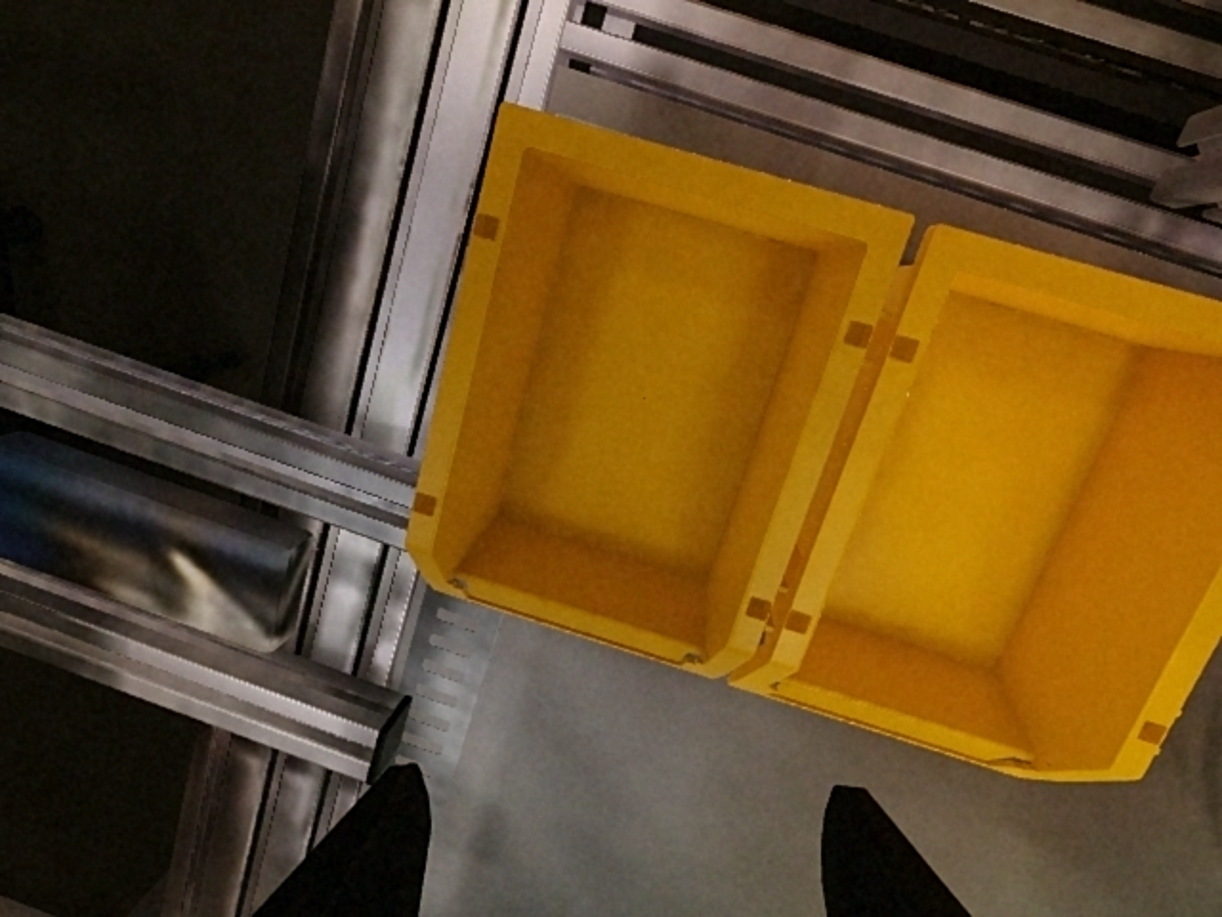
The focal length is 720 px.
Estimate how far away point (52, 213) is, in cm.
111.3
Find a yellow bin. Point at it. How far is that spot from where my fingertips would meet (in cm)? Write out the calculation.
Where the fingertips would meet: at (629, 810), depth ≈ 9.6 cm
Yellow bin: at (600, 436), depth ≈ 29.9 cm
Forward = object depth - fingertip depth = 29.9 - 9.6 = 20.3 cm
Right of the fingertips ≈ -0.7 cm
Down from the fingertips ≈ -5.6 cm
Distance = √(forward² + right² + down²) = √(20.3² + (-0.7)² + (-5.6)²) = 21.1 cm
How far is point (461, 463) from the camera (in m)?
0.238
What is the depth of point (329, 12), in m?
0.994
